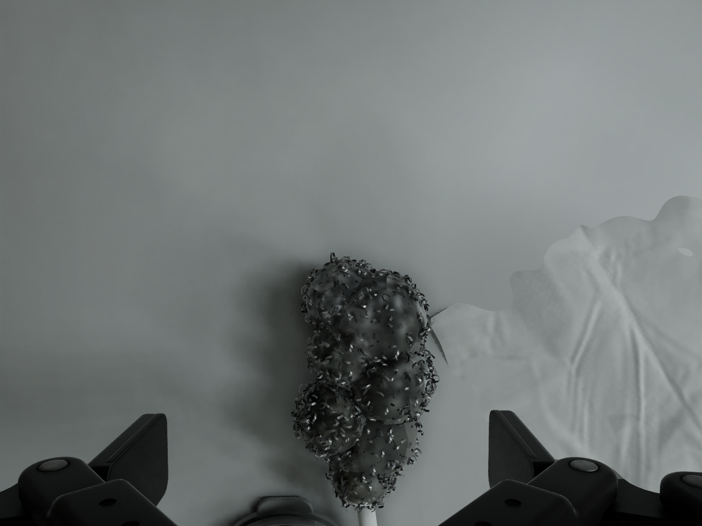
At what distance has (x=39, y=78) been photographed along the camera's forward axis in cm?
27.7

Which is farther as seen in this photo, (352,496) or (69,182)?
(69,182)

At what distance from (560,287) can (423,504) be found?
0.132 metres

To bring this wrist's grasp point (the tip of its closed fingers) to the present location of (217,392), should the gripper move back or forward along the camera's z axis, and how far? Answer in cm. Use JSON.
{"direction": "forward", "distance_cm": 11.7}

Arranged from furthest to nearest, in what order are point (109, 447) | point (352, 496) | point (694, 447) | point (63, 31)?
point (694, 447), point (63, 31), point (352, 496), point (109, 447)

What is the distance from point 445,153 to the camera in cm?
28.8

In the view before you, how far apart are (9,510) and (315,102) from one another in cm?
22.3

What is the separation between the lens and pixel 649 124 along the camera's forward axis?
0.294 metres

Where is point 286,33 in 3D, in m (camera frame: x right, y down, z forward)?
(-0.032, -0.114, 0.283)

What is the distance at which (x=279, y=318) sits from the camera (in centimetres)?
28.6

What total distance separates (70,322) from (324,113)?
0.533 ft

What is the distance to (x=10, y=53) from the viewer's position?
0.276m

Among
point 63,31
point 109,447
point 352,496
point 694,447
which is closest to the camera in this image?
point 109,447

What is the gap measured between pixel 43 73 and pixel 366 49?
0.158 meters

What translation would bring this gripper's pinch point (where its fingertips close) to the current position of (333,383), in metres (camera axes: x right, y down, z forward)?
(-0.001, 0.003, 0.075)

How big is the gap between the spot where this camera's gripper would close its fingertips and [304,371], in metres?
0.121

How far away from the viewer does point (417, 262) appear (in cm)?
28.9

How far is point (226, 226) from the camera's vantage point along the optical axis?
0.284 meters

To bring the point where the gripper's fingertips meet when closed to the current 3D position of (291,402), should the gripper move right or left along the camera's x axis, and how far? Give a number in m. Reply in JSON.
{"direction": "left", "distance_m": 0.024}

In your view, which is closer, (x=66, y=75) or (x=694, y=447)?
(x=66, y=75)

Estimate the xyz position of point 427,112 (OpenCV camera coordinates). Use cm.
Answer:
(3.9, -7.6, 28.7)

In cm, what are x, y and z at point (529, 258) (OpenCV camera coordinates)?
(9.1, -0.2, 29.2)

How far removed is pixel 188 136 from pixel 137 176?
0.105 ft

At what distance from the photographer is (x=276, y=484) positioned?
289mm

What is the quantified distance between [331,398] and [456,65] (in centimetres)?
17.5

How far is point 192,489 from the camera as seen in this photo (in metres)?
0.286
